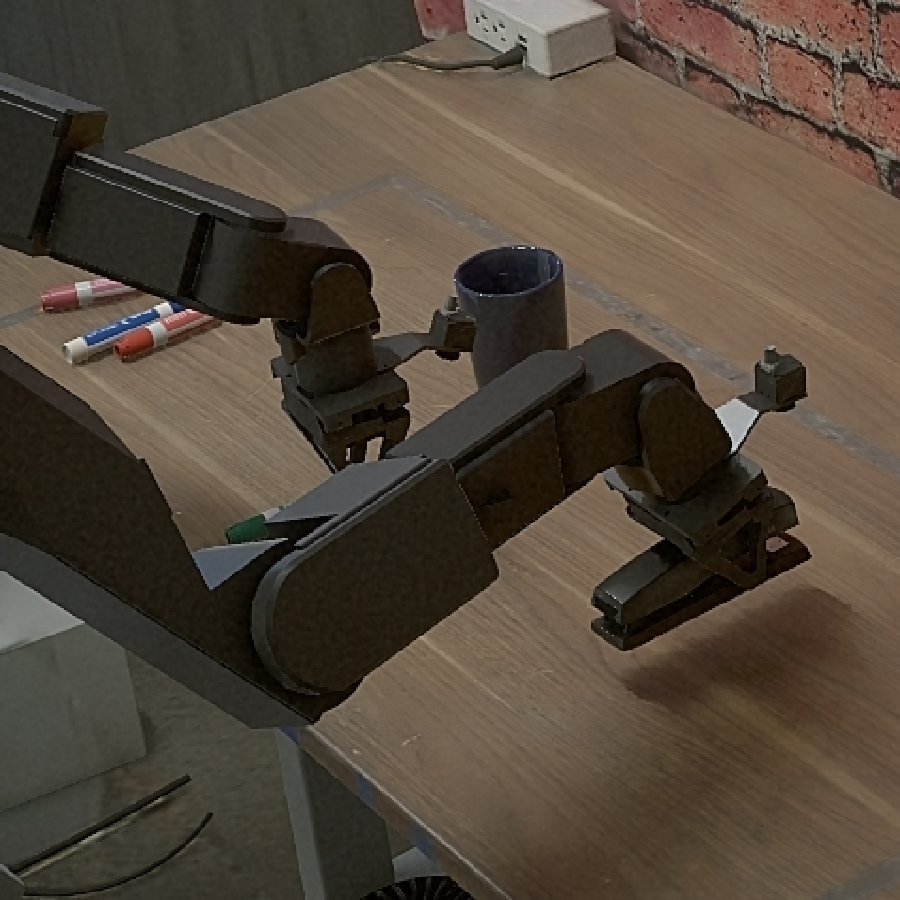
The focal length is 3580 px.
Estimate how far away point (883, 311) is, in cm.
272.6
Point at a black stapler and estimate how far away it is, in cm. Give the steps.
Position in the image: (684, 594)
Opposite edges: (640, 553), (679, 626)
Size in the image = sqrt((679 - 640)^2 + (626 - 553)^2) = 83 px
Real size ≈ 5.3 cm
Depth = focal length * real size / size in the image = 3580 * 5.3 / 83 = 228.6 cm
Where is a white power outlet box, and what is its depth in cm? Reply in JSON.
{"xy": [522, 12], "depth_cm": 317.6}
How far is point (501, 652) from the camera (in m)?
2.363
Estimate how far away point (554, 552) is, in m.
2.466
